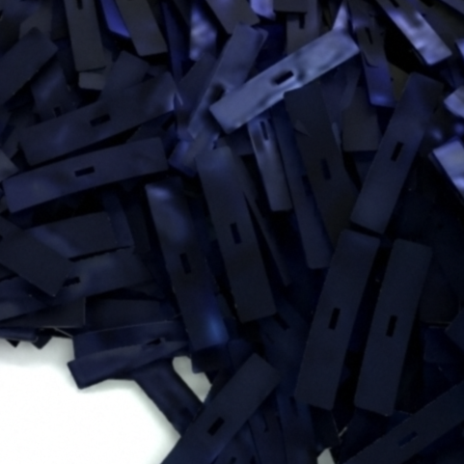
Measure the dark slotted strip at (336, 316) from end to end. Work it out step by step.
True span ≈ 9.8 cm
Endpoints: (311, 405), (360, 233)
Span in pixels = √((360 − 311)² + (405 − 233)²) = 179 px
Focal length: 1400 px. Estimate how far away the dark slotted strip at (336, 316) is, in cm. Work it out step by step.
Depth = focal length × true span / span in pixels = 1400 × 9.8 / 179 = 76.6 cm
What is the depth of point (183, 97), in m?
0.802
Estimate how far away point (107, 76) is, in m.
0.813
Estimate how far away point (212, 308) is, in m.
0.789
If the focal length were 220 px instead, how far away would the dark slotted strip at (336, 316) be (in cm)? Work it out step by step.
Depth = focal length × true span / span in pixels = 220 × 9.8 / 179 = 12.0 cm
